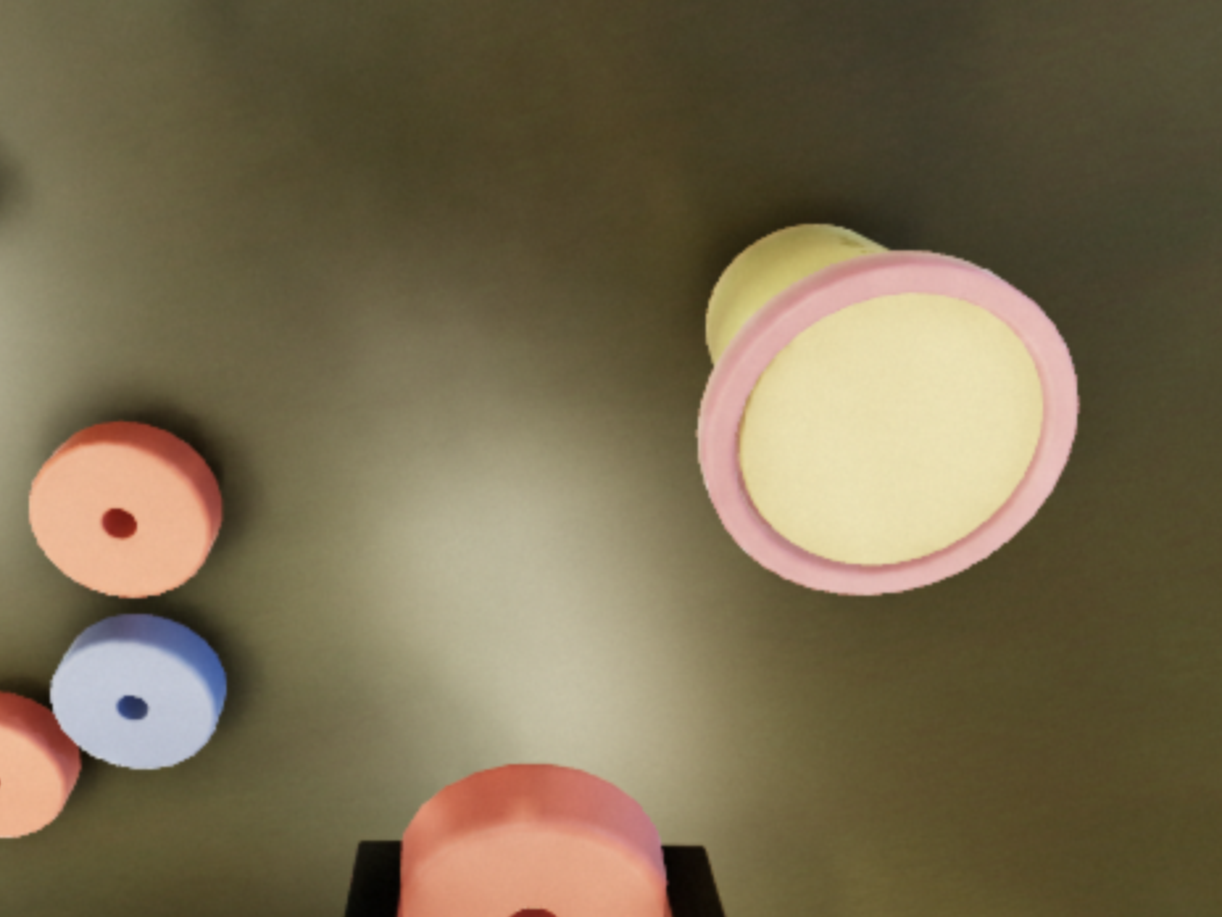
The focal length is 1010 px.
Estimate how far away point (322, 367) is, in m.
0.202
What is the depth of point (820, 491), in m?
0.153
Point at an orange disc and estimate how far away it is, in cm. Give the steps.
Position in the image: (572, 873)
Opposite edges: (402, 890), (665, 890)
Size in pixels = 665 - 402 = 263 px
Real size ≈ 3.3 cm
Depth = focal length · real size / size in pixels = 1010 · 3.3 / 263 = 12.7 cm
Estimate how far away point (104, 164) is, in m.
0.185
